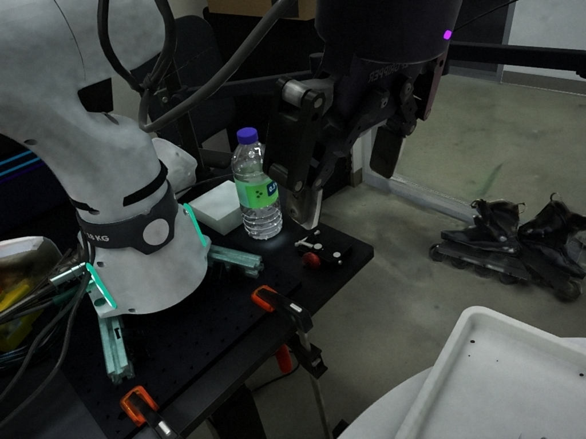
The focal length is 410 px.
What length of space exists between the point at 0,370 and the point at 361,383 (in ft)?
3.526

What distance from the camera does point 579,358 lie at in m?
0.551

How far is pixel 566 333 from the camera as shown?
1.407 meters

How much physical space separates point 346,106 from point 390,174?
4.47 inches

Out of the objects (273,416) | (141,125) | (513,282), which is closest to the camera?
(141,125)

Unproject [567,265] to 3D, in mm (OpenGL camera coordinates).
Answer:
(1024, -172, -1522)

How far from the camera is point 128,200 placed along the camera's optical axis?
459 mm

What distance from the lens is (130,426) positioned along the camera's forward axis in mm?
459

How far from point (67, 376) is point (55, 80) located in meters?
0.369

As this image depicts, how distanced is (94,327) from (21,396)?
0.373 ft

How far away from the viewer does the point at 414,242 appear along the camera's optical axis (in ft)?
6.109

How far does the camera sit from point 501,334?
610mm

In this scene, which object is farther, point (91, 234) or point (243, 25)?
point (243, 25)

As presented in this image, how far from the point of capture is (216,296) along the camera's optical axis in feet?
1.964

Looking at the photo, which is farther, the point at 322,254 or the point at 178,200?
the point at 178,200

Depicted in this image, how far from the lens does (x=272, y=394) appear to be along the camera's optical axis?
1355 millimetres

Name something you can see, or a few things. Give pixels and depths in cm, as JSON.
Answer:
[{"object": "water bottle", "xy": [265, 214], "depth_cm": 65.9}]

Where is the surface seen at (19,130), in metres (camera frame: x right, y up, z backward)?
(-0.250, 0.081, -0.373)
